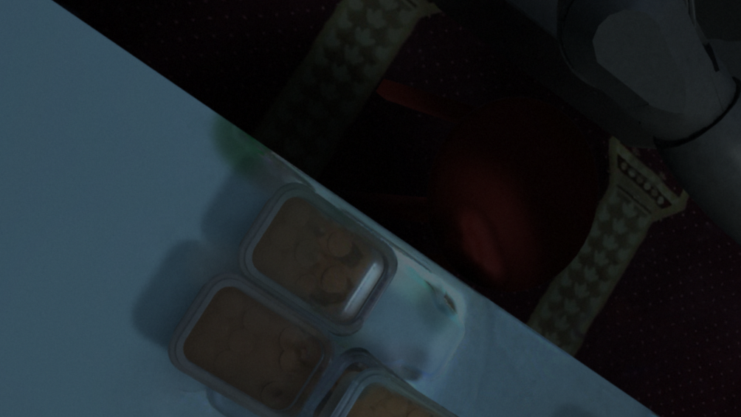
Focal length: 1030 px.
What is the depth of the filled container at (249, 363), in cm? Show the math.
Physical size ≈ 11.6 cm
Edge pixels: (187, 308), (314, 388)
Apparent size = √((314 - 187)² + (388 - 308)²) = 150 px
Depth = focal length · physical size / apparent size = 1030 · 11.6 / 150 = 79.7 cm
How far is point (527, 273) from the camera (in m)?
1.328
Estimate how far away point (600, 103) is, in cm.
158.8
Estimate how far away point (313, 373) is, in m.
0.779
